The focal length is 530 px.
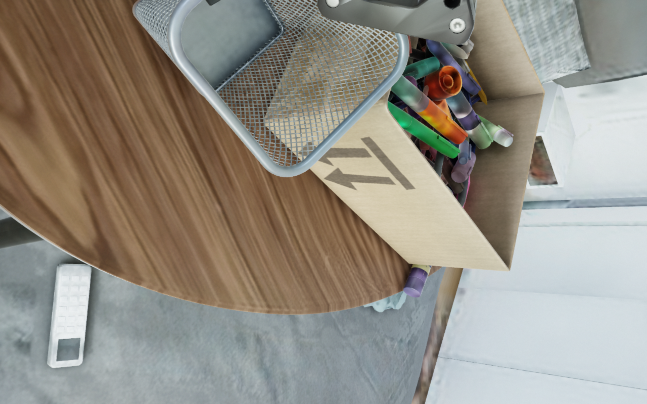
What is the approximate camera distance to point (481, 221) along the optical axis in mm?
513

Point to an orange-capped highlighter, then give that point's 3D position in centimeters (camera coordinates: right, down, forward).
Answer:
(431,117), at (8.8, -6.9, 43.4)

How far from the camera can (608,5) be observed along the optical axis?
1744 millimetres

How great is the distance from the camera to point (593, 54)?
6.187ft

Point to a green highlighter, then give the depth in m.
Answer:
(409, 125), 0.411 m

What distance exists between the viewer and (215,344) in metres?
0.943

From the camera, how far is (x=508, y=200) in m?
0.508

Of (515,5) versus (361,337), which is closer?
(361,337)

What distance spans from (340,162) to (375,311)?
3.261 ft

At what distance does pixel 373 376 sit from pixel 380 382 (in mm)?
42

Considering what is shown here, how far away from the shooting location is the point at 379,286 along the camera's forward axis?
50.0 cm

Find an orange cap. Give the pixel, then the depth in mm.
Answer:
(447, 84), 466 mm

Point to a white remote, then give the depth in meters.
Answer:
(68, 281), 0.747 meters

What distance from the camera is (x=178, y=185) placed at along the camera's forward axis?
13.25 inches

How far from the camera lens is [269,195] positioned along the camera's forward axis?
1.299 feet

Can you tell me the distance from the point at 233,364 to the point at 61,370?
30.5cm

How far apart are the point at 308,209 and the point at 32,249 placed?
0.486m

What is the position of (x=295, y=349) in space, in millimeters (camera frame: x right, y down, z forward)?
(-58, 303, 1097)

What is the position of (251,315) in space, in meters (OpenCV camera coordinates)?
(-0.136, 0.215, 1.011)

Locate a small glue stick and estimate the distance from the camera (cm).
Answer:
(411, 286), 51.9 cm

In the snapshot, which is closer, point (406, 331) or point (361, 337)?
point (361, 337)

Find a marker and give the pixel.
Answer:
[481,142]

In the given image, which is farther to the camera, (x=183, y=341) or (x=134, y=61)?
(x=183, y=341)
